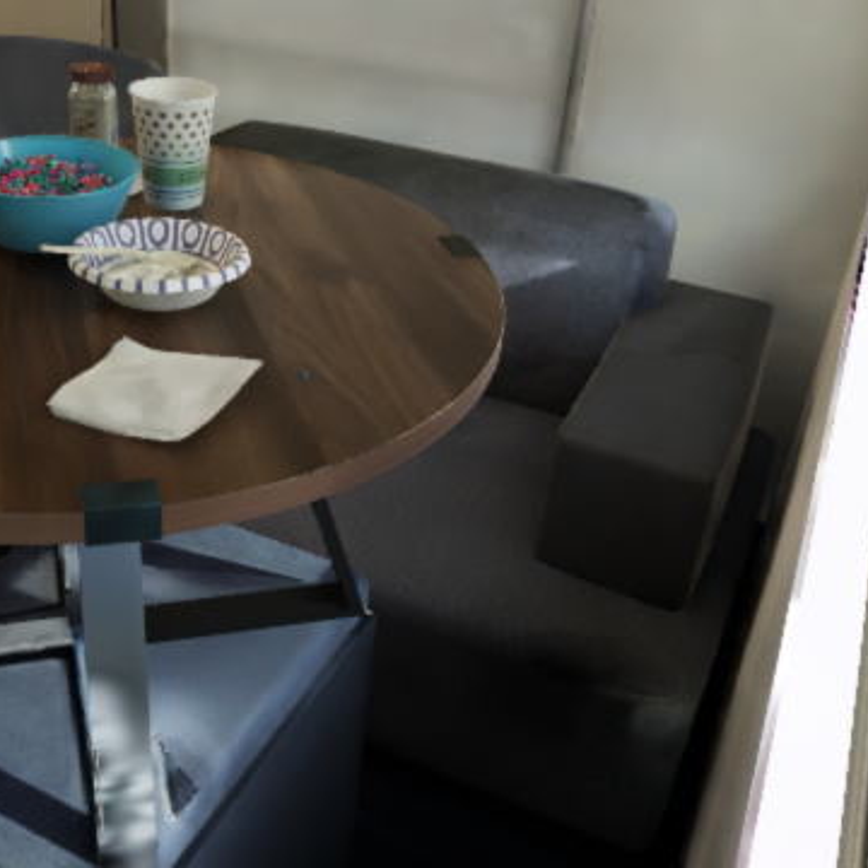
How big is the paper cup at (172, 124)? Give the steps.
Physical size ≈ 13.6 cm
Opposite edges: (172, 77), (172, 209)
Apparent size = 209 - 77 = 132 px
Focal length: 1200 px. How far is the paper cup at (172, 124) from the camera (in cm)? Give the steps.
Depth = focal length × physical size / apparent size = 1200 × 13.6 / 132 = 123.6 cm
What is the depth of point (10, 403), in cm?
86.1
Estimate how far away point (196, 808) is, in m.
1.12
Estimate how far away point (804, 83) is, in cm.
223.0
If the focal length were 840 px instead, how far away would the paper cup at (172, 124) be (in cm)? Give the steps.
Depth = focal length × physical size / apparent size = 840 × 13.6 / 132 = 86.5 cm
